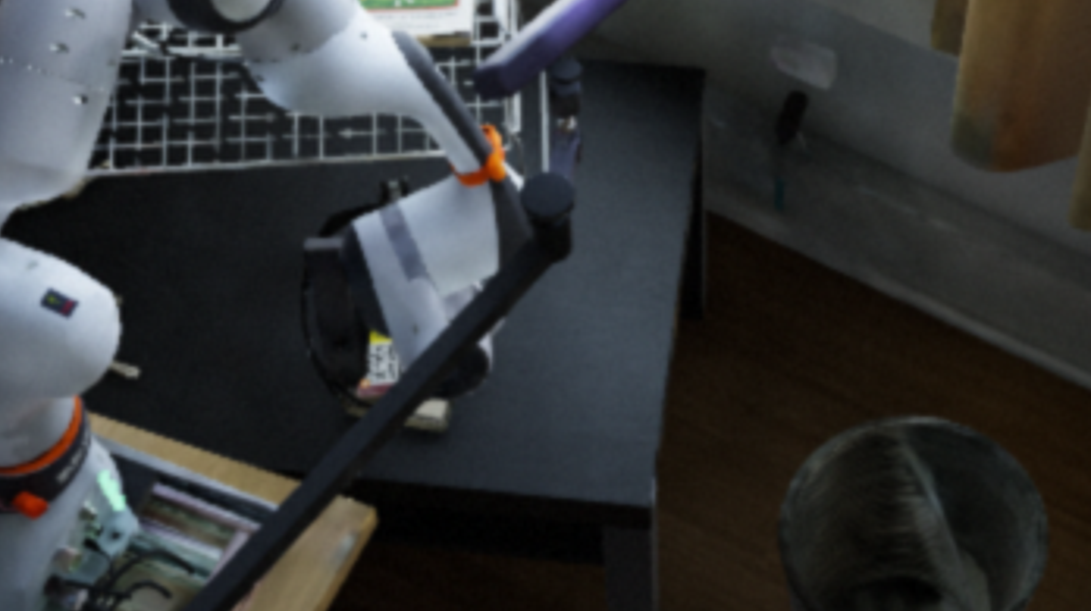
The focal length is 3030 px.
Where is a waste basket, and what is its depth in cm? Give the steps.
Position in the image: (873, 543)
Opposite edges: (781, 551), (1046, 551)
Size in the image = 1046 - 781 = 265 px
Actual size ≈ 27.1 cm
Depth = focal length × actual size / size in the image = 3030 × 27.1 / 265 = 309.9 cm
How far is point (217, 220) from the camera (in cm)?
326.3
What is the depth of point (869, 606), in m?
3.442
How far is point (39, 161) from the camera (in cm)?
239.3
